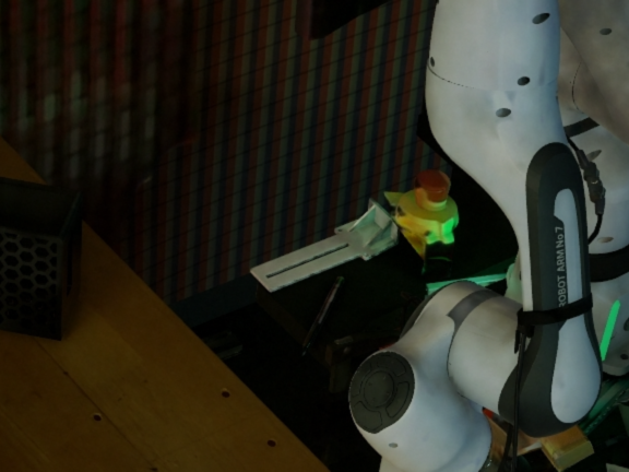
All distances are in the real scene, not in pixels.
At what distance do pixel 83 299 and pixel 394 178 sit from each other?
4.198ft

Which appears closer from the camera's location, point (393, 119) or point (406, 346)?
point (406, 346)

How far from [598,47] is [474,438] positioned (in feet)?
1.259

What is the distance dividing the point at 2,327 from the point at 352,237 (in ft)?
1.417

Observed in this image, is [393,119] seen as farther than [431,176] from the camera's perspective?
Yes

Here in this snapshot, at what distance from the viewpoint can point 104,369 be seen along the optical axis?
2.532m

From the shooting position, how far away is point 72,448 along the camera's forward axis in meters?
2.444

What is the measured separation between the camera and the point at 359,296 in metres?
2.718

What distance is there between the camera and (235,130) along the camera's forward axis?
11.636ft

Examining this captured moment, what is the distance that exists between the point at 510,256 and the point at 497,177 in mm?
696

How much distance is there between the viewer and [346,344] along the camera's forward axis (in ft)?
8.510

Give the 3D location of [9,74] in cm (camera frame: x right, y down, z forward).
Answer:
(-38.9, -20.5, 321.9)

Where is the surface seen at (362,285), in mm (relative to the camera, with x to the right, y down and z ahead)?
(51, 54, 2732)

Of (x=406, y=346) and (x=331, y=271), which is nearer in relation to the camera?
(x=406, y=346)

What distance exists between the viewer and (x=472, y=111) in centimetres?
208.9

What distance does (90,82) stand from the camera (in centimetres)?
331.5

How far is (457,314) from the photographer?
2201mm
